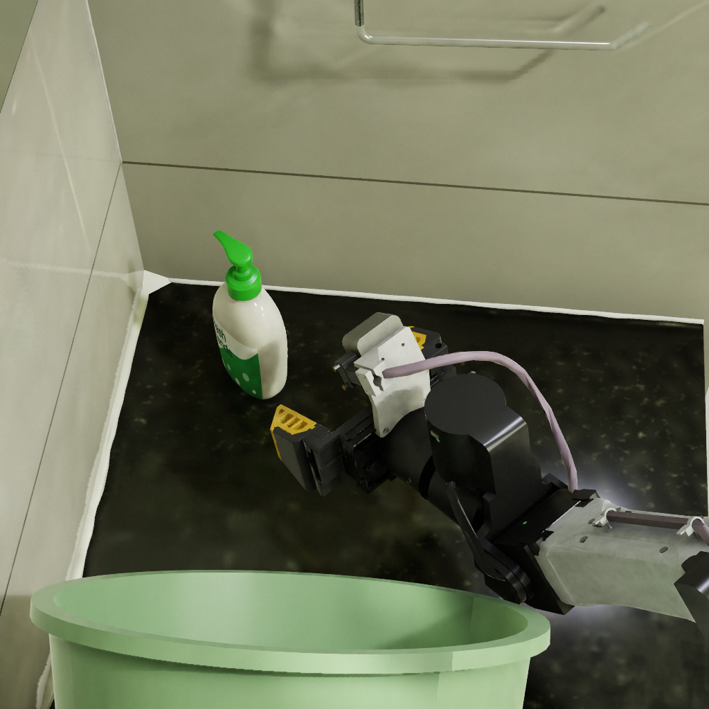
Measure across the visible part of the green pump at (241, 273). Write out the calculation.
True size ≈ 5.4 cm
Edges: (232, 237), (248, 300)
Size in the image = √((248 − 232)² + (300 − 237)²) = 65 px
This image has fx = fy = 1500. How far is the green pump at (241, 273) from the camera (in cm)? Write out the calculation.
Depth = focal length × true size / size in the image = 1500 × 5.4 / 65 = 124.6 cm
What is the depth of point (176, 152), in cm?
125.5
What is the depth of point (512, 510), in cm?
106.0
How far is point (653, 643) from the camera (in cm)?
118.7
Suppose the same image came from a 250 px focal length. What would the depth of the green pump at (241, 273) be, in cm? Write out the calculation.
Depth = focal length × true size / size in the image = 250 × 5.4 / 65 = 20.8 cm
